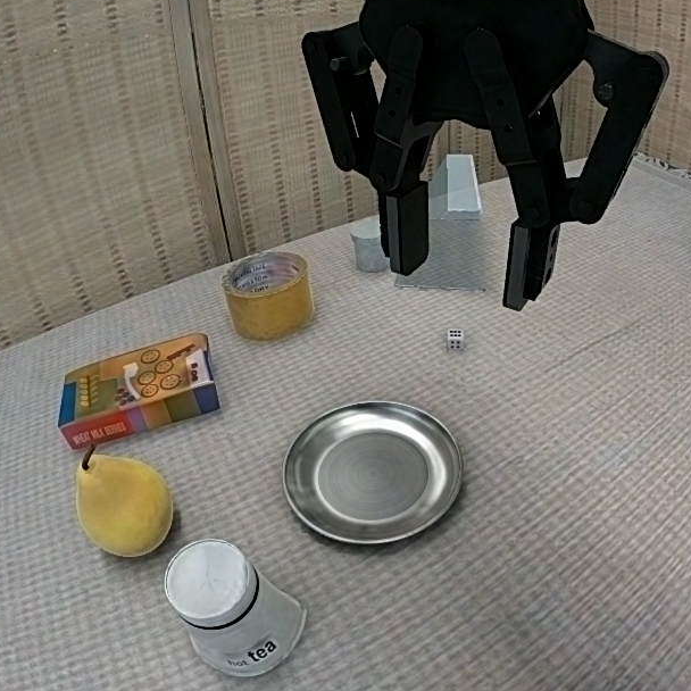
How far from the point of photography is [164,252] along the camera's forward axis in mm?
724

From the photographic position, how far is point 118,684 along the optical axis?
26.7 cm

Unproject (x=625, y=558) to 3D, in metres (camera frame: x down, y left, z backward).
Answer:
(0.152, -0.190, -0.297)

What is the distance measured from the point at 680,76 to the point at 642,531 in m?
1.009

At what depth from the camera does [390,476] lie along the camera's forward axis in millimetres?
385

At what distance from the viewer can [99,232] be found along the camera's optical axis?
647 millimetres

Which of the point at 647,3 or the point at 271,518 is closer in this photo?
the point at 271,518

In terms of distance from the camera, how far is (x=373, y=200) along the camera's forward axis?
904 millimetres

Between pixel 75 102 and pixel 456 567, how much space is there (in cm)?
65.9

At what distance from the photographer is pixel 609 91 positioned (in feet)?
0.395

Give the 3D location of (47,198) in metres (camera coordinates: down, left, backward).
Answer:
(-0.185, 0.398, -0.578)

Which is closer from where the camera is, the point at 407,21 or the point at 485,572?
the point at 407,21

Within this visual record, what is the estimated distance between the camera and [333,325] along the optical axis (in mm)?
548

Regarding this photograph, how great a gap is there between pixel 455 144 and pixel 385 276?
48.6 centimetres

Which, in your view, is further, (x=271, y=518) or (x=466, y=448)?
(x=466, y=448)

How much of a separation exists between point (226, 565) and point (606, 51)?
0.959 feet

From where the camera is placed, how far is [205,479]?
40.3 cm
